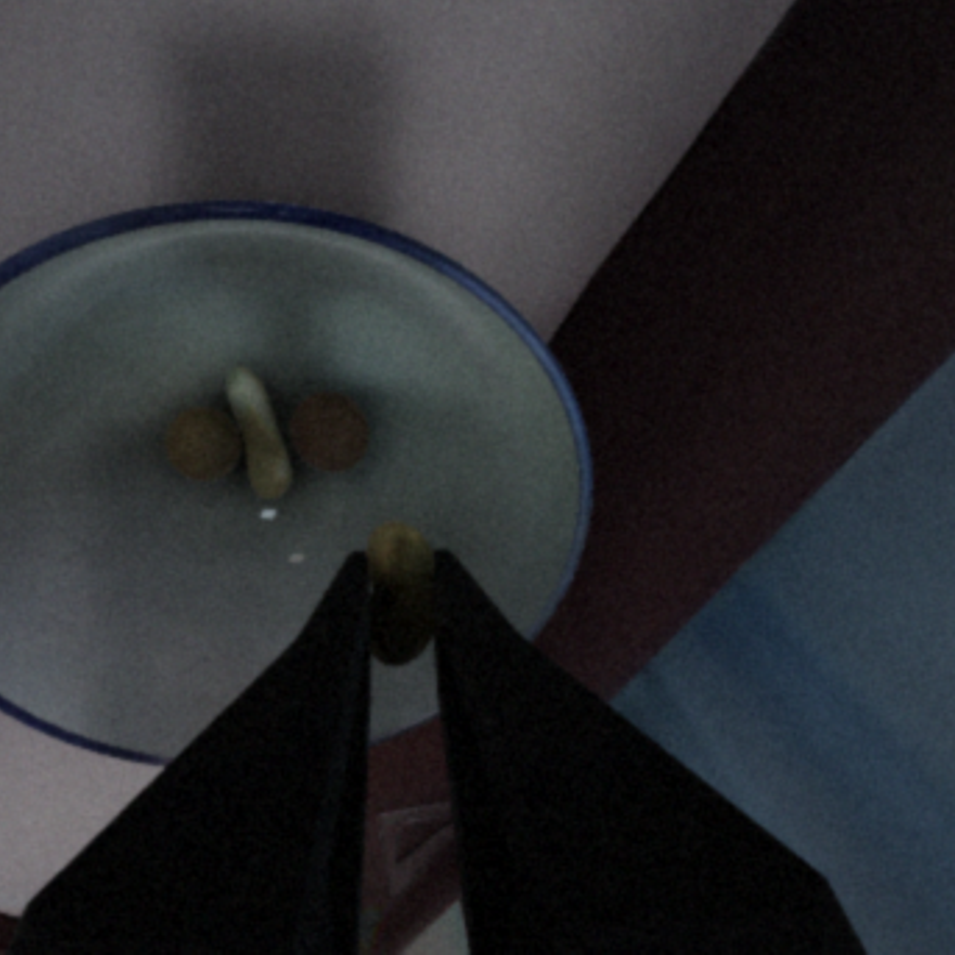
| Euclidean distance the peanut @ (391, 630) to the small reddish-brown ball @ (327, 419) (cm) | 7.0 |
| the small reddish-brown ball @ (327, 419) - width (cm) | 2.2 |
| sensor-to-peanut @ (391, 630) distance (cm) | 11.3 |
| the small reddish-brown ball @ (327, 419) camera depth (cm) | 16.8 |
